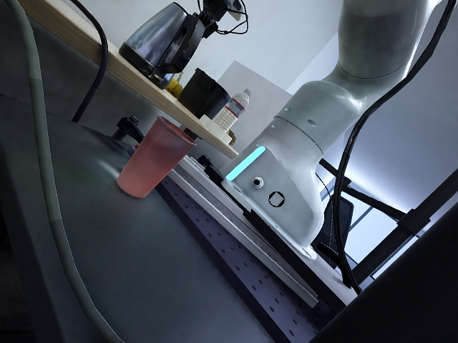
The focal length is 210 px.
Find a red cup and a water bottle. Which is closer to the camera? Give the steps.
Red cup: at (164, 148), depth ≈ 22.1 cm
Water bottle: at (230, 114), depth ≈ 72.6 cm
Depths: 22.1 < 72.6
Closer to the camera: red cup
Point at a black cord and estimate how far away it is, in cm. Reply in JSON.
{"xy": [78, 113], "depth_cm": 33.6}
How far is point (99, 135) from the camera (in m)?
0.321
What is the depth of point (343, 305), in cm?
23.5
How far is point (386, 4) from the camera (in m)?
0.255
